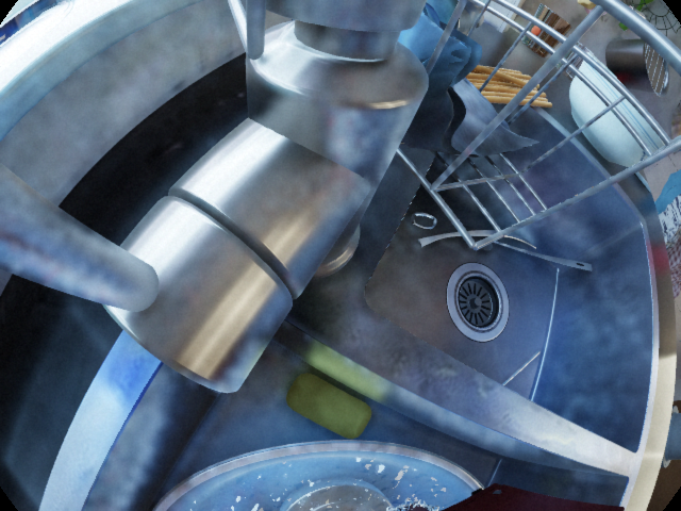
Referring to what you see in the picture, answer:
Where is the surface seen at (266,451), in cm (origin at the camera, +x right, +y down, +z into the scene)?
(-5.4, 14.3, 16.7)

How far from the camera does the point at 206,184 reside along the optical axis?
0.153 feet

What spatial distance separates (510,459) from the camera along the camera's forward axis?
26.4cm

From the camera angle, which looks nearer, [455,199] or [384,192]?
[384,192]

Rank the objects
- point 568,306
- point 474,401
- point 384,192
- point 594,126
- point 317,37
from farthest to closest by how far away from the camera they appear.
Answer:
point 568,306 → point 594,126 → point 384,192 → point 474,401 → point 317,37

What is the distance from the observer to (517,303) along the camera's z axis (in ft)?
1.185

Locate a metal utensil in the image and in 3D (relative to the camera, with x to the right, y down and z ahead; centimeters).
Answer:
(565, 261), at (34.9, 0.9, 34.3)

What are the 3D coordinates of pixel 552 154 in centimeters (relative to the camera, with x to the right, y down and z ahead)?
(27.0, -12.8, 27.4)

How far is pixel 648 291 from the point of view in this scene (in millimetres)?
193

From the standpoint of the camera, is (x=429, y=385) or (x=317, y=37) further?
(x=429, y=385)

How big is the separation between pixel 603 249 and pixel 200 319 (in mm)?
506

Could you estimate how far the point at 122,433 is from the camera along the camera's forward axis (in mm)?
79

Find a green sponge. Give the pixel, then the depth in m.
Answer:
(352,419), 0.253 m

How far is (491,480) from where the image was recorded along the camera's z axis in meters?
0.264

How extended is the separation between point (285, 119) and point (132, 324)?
45 mm

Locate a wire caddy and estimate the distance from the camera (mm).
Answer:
(618,177), 42 mm

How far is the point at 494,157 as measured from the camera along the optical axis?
33.2cm

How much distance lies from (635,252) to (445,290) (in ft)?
0.961

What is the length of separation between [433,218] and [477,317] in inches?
5.98

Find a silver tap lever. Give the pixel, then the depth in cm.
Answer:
[60, 238], 1.8 cm

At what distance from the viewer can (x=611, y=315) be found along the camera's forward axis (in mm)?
243
